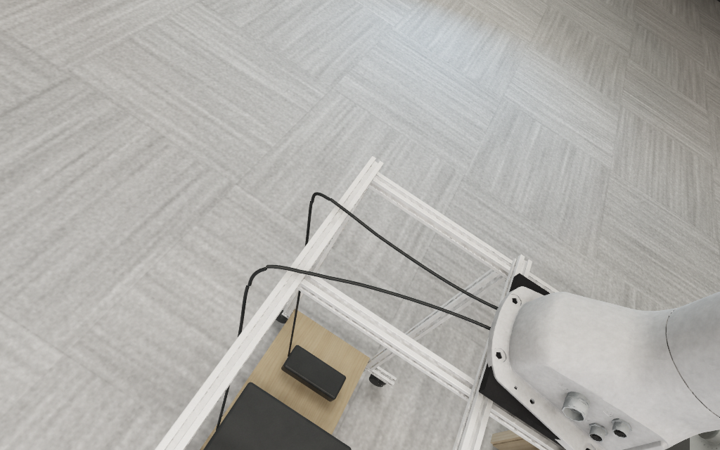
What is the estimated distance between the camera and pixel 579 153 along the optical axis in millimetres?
2051

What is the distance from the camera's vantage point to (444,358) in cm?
126.6

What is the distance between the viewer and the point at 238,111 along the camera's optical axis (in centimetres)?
147.7

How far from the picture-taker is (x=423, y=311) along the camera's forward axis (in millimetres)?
1322

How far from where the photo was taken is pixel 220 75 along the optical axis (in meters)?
1.534

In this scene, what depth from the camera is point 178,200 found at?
1.236 m

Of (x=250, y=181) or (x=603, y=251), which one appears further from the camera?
(x=603, y=251)

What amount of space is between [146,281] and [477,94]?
1.593 m

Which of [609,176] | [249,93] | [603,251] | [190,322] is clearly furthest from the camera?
[609,176]

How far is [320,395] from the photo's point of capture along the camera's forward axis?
101.0cm

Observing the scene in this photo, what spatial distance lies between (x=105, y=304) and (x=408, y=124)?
1.211 meters

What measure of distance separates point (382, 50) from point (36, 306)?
1574 mm

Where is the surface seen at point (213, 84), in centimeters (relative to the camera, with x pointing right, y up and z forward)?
(-50.1, 48.1, 150.3)

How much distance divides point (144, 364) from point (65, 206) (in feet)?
1.523

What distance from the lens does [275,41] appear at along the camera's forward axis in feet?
5.668

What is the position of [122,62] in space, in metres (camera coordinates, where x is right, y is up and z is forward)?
(-0.764, 0.522, 1.417)

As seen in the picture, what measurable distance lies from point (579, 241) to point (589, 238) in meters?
0.066

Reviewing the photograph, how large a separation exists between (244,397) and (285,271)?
1.794 ft

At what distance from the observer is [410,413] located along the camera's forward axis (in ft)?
3.770

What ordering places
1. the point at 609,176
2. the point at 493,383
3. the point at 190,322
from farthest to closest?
1. the point at 609,176
2. the point at 190,322
3. the point at 493,383

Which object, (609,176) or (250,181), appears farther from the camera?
(609,176)

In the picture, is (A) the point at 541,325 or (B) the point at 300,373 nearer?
(A) the point at 541,325

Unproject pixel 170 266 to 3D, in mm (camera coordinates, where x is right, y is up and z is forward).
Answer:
(-488, -106, 1134)
